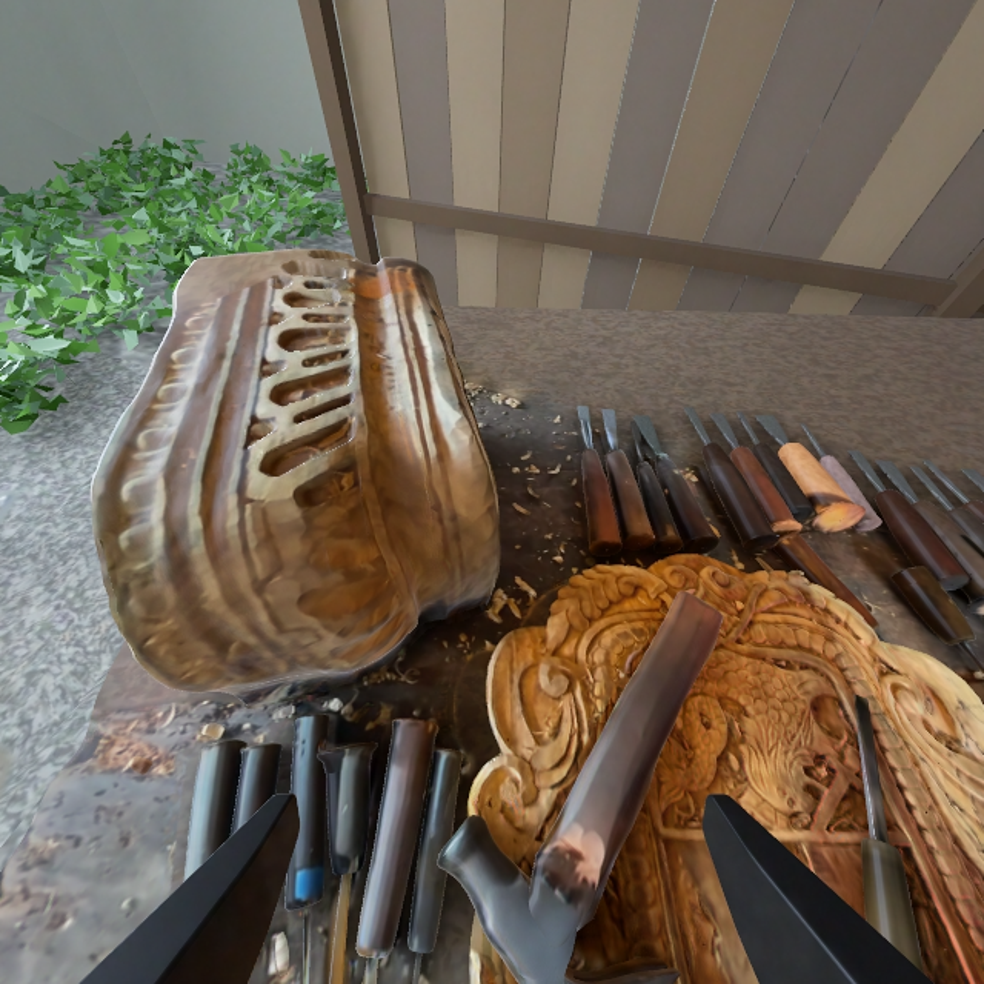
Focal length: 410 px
forward reach from fingertips to the chisel @ <303, 880> (cm):
13.5
the brown handled hammer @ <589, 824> camera distance (cm):
23.8
in-plane offset from the gripper's centerline to the olive-brown handled chisel @ <892, 914> (cm; positive means right and down):
21.5, 18.8
Cam view up-or-down from the gripper axis for the chisel @ <303, 880>:
down
end effector tip to the point at <202, 669> distance (cm):
25.7
